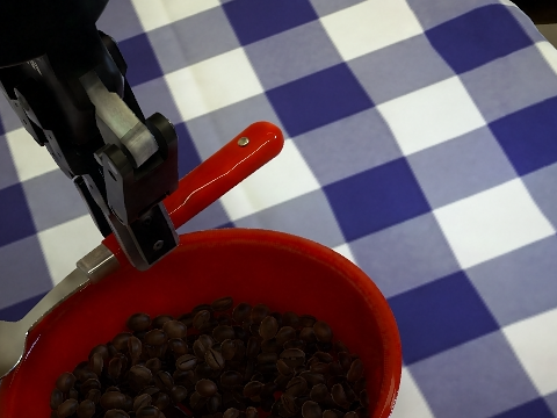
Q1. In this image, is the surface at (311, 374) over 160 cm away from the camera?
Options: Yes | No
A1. No

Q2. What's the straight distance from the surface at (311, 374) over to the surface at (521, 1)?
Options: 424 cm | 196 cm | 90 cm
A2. 90 cm

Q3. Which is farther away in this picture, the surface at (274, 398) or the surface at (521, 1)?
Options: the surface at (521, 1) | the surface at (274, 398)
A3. the surface at (521, 1)

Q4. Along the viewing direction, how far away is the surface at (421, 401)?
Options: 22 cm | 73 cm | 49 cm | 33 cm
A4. 73 cm

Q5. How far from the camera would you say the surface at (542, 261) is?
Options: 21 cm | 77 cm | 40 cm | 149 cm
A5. 77 cm

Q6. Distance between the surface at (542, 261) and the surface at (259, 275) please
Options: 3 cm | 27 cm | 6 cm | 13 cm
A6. 13 cm

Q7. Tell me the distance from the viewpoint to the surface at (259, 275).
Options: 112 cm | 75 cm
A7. 75 cm

